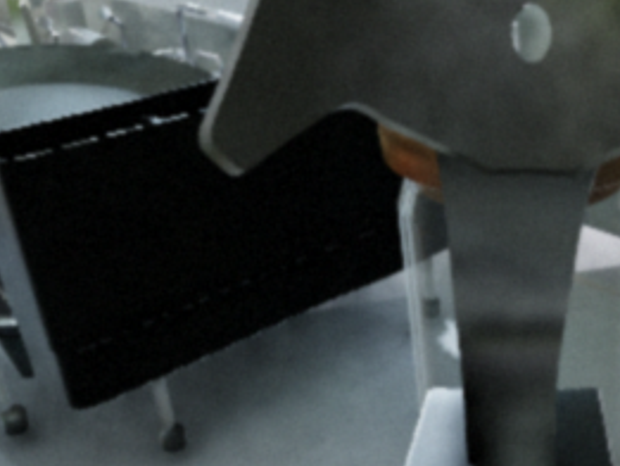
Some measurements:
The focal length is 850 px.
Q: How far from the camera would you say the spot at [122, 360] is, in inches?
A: It's roughly 18.4 inches from the lens.
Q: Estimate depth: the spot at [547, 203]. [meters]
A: I'd estimate 0.079 meters.
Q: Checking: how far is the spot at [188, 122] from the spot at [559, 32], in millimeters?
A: Straight line: 374 millimeters.
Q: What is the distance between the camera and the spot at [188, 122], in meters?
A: Around 0.446 meters.
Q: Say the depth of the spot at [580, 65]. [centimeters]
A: Depth: 8.1 centimeters.
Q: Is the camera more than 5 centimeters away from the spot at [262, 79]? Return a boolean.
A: True
